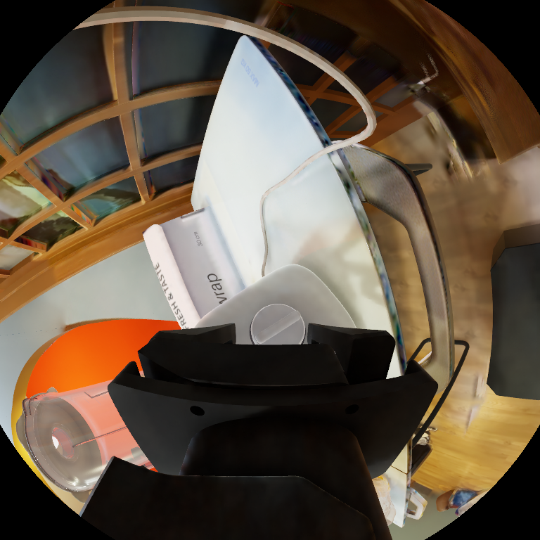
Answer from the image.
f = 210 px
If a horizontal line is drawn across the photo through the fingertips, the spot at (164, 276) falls above it.
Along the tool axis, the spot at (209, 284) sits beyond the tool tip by 26.5 cm.
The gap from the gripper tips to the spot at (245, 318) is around 3.2 cm.
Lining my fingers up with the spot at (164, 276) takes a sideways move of 20.1 cm to the left.
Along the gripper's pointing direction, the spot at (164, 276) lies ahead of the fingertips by 22.4 cm.
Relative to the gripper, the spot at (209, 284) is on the left.
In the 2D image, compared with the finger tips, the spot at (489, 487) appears lower.
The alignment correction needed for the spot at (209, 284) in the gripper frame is 12.1 cm to the left and 3.6 cm down.
